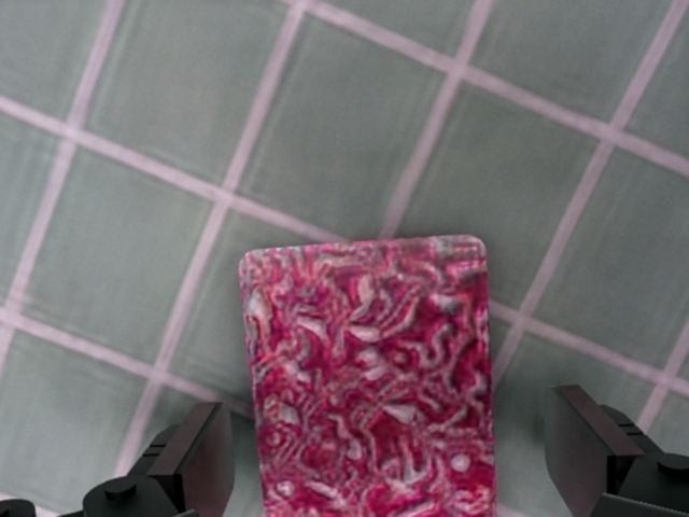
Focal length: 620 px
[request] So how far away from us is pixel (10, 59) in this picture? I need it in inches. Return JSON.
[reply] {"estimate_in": 5.5}
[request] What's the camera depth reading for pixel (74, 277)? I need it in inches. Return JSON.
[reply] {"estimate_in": 5.8}
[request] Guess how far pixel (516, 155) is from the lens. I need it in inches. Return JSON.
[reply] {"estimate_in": 5.6}
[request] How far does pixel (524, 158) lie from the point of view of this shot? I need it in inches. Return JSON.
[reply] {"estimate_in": 5.6}
